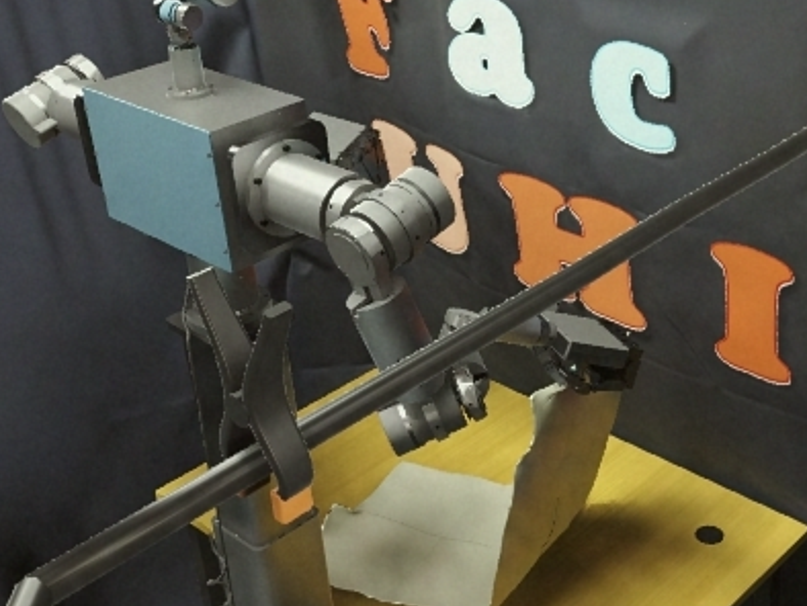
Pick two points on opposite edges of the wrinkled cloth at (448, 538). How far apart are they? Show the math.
Physical size ≈ 55.7 cm
Edge pixels: (350, 589), (601, 459)
Size in the image = √((601 - 350)² + (589 - 459)²) = 283 px
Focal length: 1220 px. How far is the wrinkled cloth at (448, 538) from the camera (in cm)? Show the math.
Depth = focal length × physical size / size in the image = 1220 × 55.7 / 283 = 240.1 cm
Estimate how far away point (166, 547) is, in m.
3.249
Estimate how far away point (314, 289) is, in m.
3.133
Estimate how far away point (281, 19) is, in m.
2.824
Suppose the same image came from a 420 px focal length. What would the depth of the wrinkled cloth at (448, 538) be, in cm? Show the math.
Depth = focal length × physical size / size in the image = 420 × 55.7 / 283 = 82.7 cm
